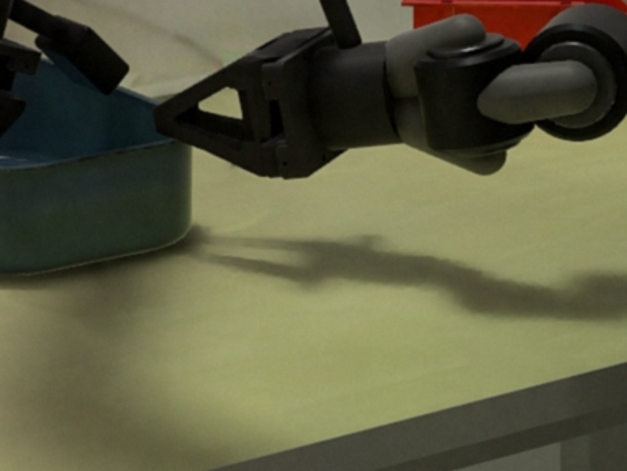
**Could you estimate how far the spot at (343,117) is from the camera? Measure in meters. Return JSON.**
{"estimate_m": 2.02}

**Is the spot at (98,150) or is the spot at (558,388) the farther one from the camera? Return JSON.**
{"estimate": "spot at (98,150)"}

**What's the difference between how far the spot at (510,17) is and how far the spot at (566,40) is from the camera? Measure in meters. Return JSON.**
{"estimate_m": 0.40}

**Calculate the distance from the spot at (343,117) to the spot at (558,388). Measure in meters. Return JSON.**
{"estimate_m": 0.22}

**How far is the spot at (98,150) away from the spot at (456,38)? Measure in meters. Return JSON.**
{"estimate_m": 0.32}

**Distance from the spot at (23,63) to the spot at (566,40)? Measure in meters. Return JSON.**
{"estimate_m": 0.32}

